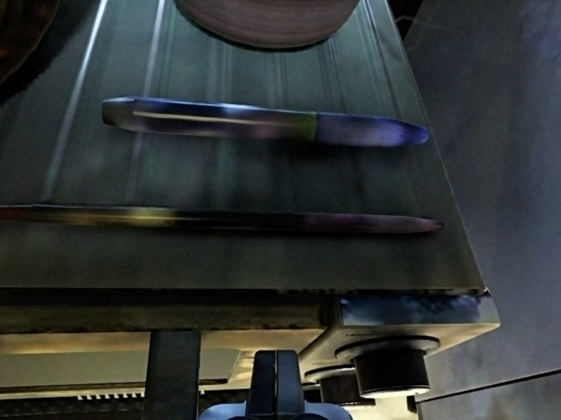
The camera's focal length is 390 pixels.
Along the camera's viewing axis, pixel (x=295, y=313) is 13.9 cm out.
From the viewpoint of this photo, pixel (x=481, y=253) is 27.8 cm away.
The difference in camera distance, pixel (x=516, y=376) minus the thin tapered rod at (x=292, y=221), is 8.9 cm.
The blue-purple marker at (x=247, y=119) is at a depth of 16.1 cm.
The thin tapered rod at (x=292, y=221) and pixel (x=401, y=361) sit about 7.2 cm from each other.
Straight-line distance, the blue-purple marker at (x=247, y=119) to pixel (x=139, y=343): 9.6 cm.
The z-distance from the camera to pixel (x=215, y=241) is 14.4 cm.
